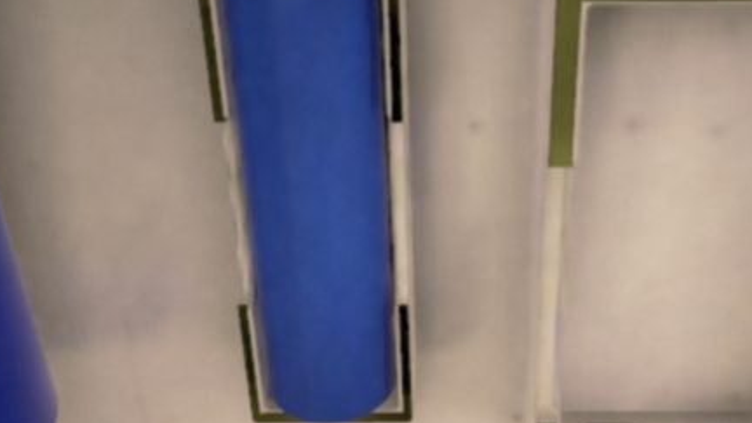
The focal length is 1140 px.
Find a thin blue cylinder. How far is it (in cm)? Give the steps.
Location: (310, 340)
Opposite edges: (247, 200), (386, 194)
Apparent size = √((386 - 247)² + (200 - 194)²) = 139 px
Physical size ≈ 1.4 cm
Depth = focal length × physical size / apparent size = 1140 × 1.4 / 139 = 11.5 cm
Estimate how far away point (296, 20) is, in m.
0.10
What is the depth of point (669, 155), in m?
0.12
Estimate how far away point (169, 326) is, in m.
0.14
